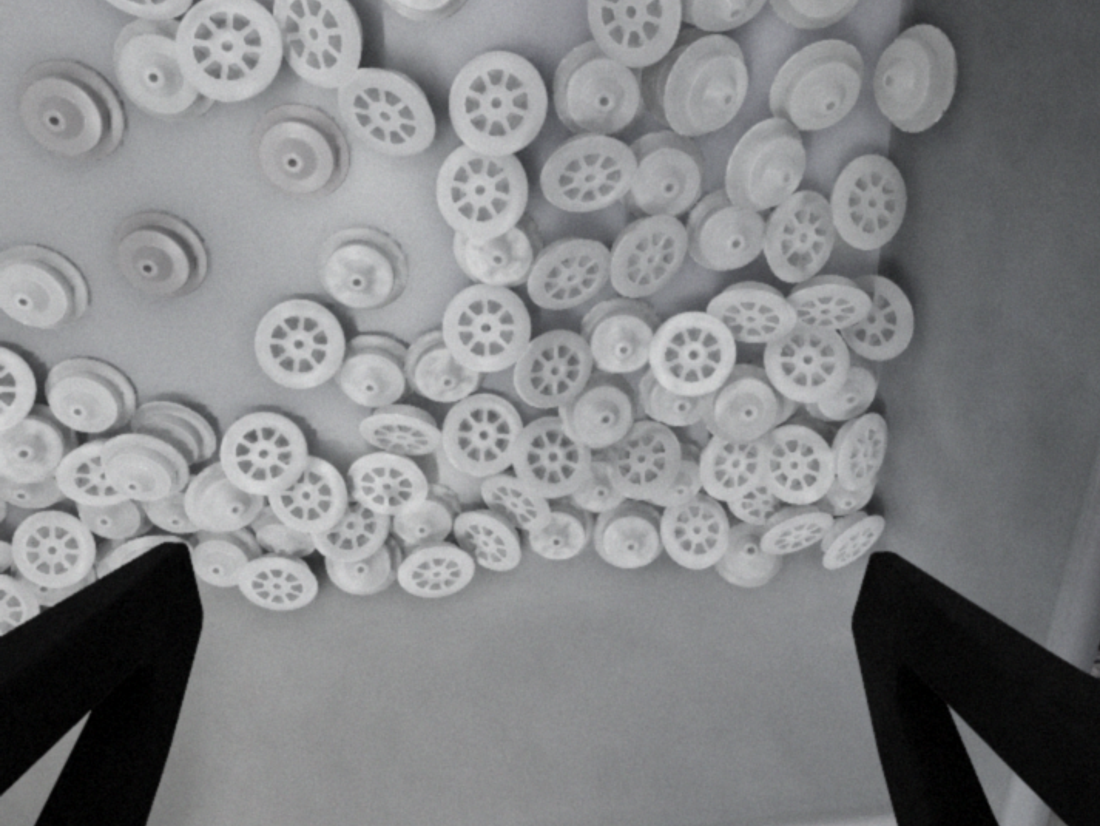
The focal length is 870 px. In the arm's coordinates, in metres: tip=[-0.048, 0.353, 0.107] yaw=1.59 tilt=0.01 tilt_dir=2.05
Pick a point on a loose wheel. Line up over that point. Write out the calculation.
Loose wheel: pixel (423, 2)
Going straight down, the gripper lands at: (538, 184)
Error right in the image ≈ -0.032 m
Error up in the image ≈ 0.051 m
Image right, in the arm's axes = (cos(yaw), sin(yaw)) = (cos(1.59), sin(1.59)) = (-0.019, 1.000)
Image up, in the arm's axes = (-sin(yaw), cos(yaw)) = (-1.000, -0.019)
Move = error right · image right + error up · image up = -0.032 · (-0.019, 1.000) + 0.051 · (-1.000, -0.019) = (-0.050, -0.033) m
Target = tip + move = (-0.048, 0.353) + (-0.050, -0.033) = (-0.098, 0.320) m
Length of the move = √((-0.050)² + (-0.033)²) = 0.060 m
Lined up before moving (within 0.02 m)? 0.060 ≥ 0.02, so no
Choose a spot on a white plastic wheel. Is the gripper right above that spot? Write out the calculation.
White plastic wheel: pixel (167, 243)
Going straight down, the gripper lands at: (538, 184)
Error right in the image ≈ -0.109 m
Error up in the image ≈ -0.020 m
Image right, in the arm's axes = (cos(yaw), sin(yaw)) = (cos(1.59), sin(1.59)) = (-0.019, 1.000)
Image up, in the arm's axes = (-sin(yaw), cos(yaw)) = (-1.000, -0.019)
Move = error right · image right + error up · image up = -0.109 · (-0.019, 1.000) + (-0.020) · (-1.000, -0.019) = (0.022, -0.109) m
Target = tip + move = (-0.048, 0.353) + (0.022, -0.109) = (-0.026, 0.244) m
Length of the move = √(0.022² + (-0.109)²) = 0.111 m
Lined up (within 0.02 m)? 0.111 ≥ 0.02, so no
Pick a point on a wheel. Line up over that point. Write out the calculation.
Wheel: pixel (873, 204)
Going straight down, the gripper lands at: (538, 184)
Error right in the image ≈ 0.102 m
Error up in the image ≈ 0.001 m
Image right, in the arm's axes = (cos(yaw), sin(yaw)) = (cos(1.59), sin(1.59)) = (-0.019, 1.000)
Image up, in the arm's axes = (-sin(yaw), cos(yaw)) = (-1.000, -0.019)
Move = error right · image right + error up · image up = 0.102 · (-0.019, 1.000) + 0.001 · (-1.000, -0.019) = (-0.003, 0.102) m
Target = tip + move = (-0.048, 0.353) + (-0.003, 0.102) = (-0.051, 0.455) m
Length of the move = √((-0.003)² + 0.102²) = 0.102 m
Lined up before moving (within 0.02 m)? 0.102 ≥ 0.02, so no
